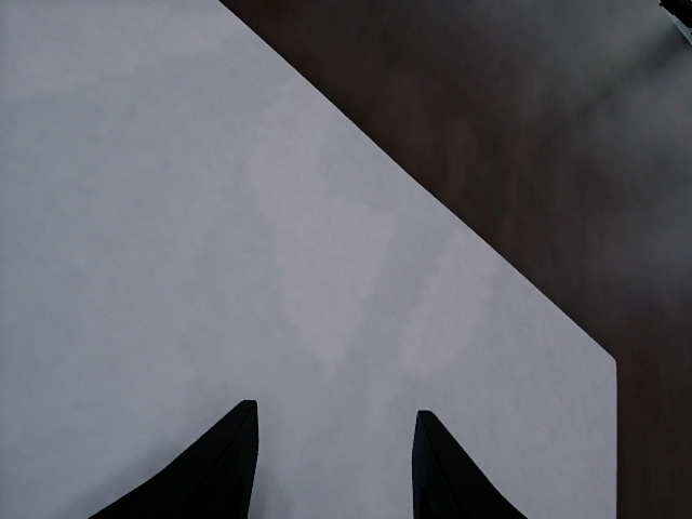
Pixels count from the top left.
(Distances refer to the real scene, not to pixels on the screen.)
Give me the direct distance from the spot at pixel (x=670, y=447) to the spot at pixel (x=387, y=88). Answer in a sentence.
The vector from the spot at pixel (x=670, y=447) to the spot at pixel (x=387, y=88) has a length of 238 mm.
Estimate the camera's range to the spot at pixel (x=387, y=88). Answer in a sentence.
The spot at pixel (x=387, y=88) sits 244 mm from the camera.
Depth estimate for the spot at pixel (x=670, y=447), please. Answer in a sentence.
The spot at pixel (x=670, y=447) is at a depth of 268 mm.
